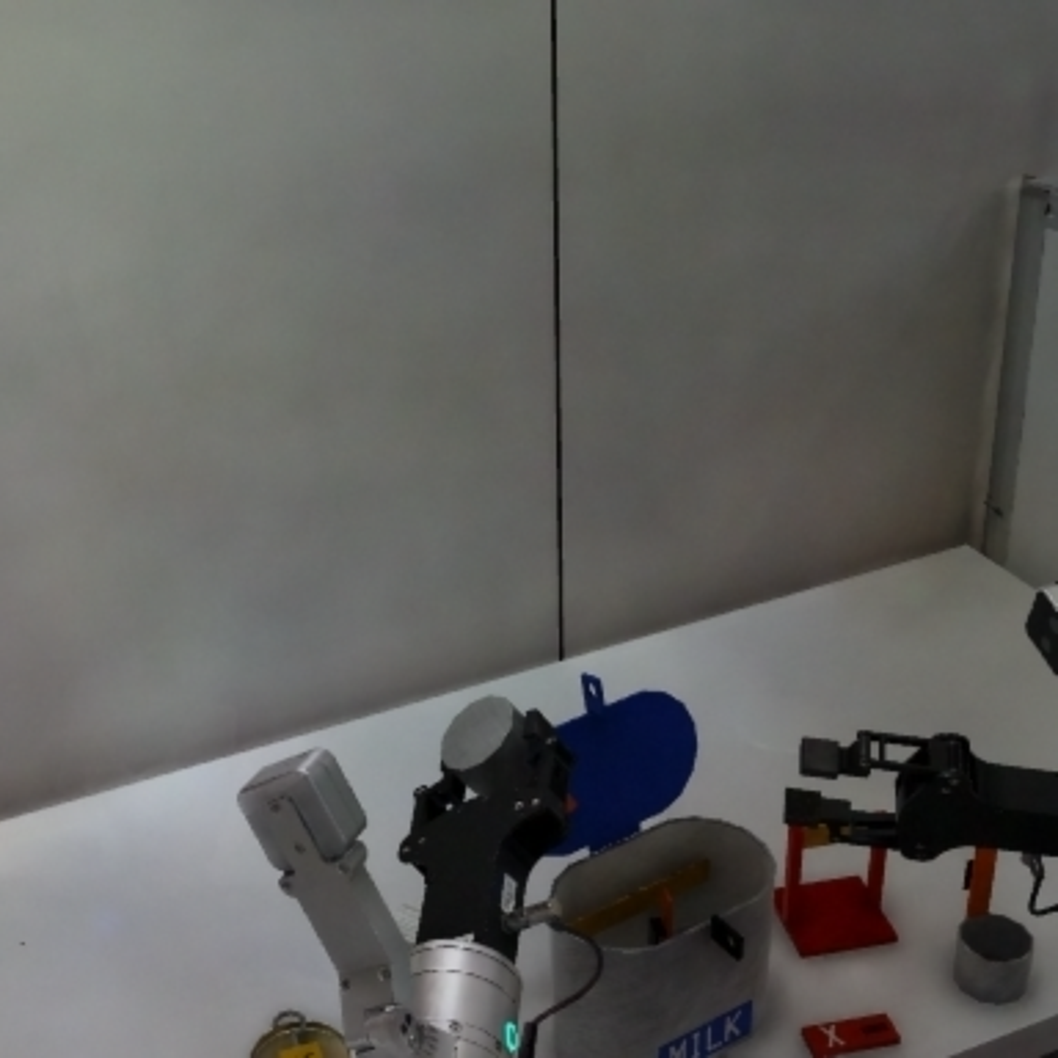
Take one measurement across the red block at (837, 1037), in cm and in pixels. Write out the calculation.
Actual size: about 6.0 cm
Edge pixels: (804, 1043), (895, 1028)
Size in the image = sqrt((895 - 804)^2 + (1043 - 1028)^2) = 92 px
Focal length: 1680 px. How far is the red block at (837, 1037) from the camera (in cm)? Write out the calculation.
Depth = focal length * actual size / size in the image = 1680 * 6.0 / 92 = 109.6 cm
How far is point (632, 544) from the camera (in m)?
1.445
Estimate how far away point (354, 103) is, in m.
1.178
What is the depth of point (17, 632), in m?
1.263
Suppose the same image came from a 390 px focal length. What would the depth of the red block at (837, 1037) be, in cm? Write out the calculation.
Depth = focal length * actual size / size in the image = 390 * 6.0 / 92 = 25.4 cm
